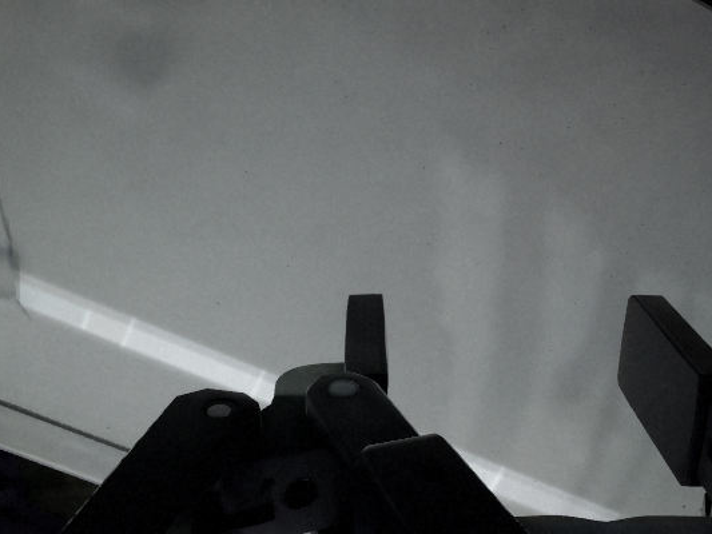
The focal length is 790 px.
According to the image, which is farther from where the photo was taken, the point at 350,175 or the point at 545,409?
the point at 545,409

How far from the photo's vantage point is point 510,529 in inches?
3.34

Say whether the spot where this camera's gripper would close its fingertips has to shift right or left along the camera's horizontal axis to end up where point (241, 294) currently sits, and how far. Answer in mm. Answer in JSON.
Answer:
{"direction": "left", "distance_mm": 67}

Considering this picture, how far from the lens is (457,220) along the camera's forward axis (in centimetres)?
24.0

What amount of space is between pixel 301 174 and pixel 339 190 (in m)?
0.012

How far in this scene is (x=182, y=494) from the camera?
98 millimetres

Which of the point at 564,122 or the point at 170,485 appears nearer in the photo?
the point at 170,485

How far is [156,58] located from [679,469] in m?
0.169

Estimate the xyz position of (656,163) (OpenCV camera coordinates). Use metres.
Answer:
(0.089, -0.031, 0.234)

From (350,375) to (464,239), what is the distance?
4.91 inches

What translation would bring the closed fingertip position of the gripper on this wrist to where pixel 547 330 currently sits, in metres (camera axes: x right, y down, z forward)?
(0.030, 0.006, 0.082)

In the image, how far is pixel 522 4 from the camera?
8.58 inches

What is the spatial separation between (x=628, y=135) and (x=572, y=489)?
124 millimetres

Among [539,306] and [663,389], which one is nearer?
[663,389]

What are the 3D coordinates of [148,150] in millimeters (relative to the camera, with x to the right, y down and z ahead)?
(-61, -34, 233)

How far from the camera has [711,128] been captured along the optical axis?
0.230m

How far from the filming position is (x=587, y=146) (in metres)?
0.232

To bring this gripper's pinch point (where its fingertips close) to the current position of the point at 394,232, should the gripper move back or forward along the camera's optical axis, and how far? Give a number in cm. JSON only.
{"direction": "forward", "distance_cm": 7.0}

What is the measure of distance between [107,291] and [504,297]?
12.4 cm

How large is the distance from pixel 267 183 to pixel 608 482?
156 millimetres

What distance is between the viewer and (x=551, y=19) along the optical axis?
21.9 cm

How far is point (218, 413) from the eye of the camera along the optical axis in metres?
0.116

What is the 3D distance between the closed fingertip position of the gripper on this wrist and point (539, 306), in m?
0.084

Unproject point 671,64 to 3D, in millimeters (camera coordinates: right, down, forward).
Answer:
(89, -57, 224)

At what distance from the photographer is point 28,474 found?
492 millimetres

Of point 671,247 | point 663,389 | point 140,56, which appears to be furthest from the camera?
point 671,247

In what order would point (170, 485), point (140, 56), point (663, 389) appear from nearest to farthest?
point (170, 485), point (663, 389), point (140, 56)
